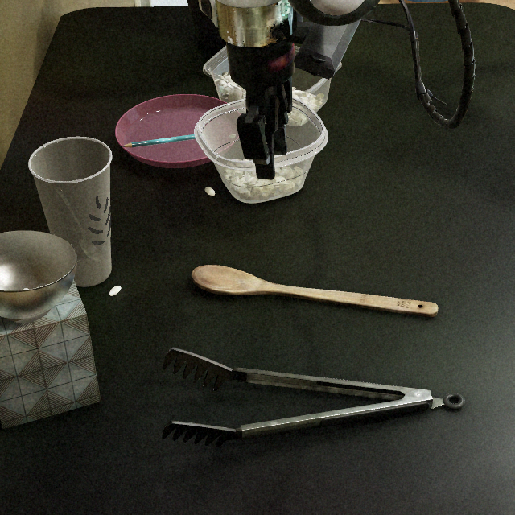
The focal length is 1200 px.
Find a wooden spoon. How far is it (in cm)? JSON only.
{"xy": [210, 275], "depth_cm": 148.6}
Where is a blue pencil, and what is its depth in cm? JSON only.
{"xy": [130, 146], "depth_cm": 170.0}
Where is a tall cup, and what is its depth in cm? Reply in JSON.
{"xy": [73, 204], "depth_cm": 139.3}
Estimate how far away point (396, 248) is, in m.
1.530
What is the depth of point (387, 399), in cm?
131.1
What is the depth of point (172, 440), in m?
1.279
